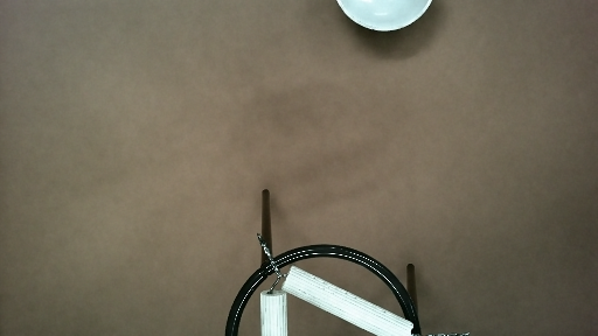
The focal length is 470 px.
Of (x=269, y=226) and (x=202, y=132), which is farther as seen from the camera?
(x=202, y=132)

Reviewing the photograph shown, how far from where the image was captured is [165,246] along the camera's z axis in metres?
0.321

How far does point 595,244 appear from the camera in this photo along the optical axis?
32.0 cm

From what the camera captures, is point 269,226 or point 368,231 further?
point 368,231

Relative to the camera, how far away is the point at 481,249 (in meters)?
0.320

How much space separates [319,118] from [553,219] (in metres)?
0.174

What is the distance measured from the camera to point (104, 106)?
0.321m

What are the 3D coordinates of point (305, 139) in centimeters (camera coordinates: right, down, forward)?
(0.4, -2.0, 32.1)

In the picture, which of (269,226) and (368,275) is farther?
(368,275)

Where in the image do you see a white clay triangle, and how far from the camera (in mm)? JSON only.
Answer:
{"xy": [318, 287], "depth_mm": 185}

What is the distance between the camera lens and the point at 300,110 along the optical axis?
32.1 cm

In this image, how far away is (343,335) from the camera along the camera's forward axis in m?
0.321

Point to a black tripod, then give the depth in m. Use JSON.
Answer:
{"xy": [387, 277], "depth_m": 0.192}

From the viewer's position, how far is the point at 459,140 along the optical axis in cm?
32.1

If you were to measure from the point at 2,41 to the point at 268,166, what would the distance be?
202 millimetres

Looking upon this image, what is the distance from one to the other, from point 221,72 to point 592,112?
0.256 metres

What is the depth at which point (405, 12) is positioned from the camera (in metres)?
0.309

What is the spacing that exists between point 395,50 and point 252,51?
98 mm

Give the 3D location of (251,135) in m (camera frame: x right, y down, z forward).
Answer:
(-0.032, -0.022, 0.321)
